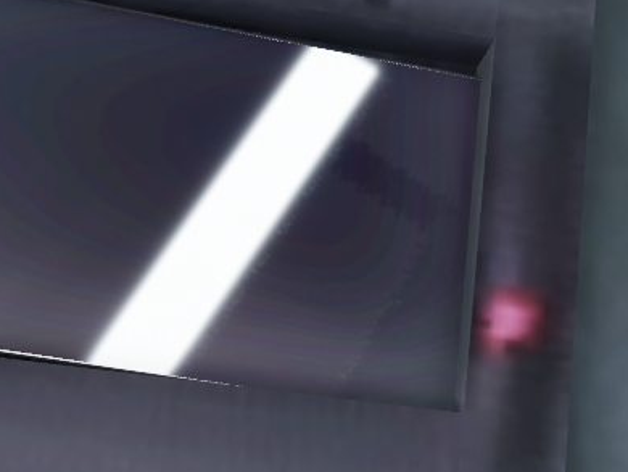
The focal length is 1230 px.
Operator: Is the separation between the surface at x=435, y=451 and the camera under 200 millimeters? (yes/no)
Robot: No.
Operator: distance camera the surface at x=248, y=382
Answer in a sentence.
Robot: The depth of the surface at x=248, y=382 is 251 millimeters.
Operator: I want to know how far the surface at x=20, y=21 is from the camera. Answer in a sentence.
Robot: Looking through the camera, the surface at x=20, y=21 is about 264 millimeters away.
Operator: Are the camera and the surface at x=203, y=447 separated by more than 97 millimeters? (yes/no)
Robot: Yes.
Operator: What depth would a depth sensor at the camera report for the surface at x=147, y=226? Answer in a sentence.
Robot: The z-distance from the camera to the surface at x=147, y=226 is 257 millimeters.
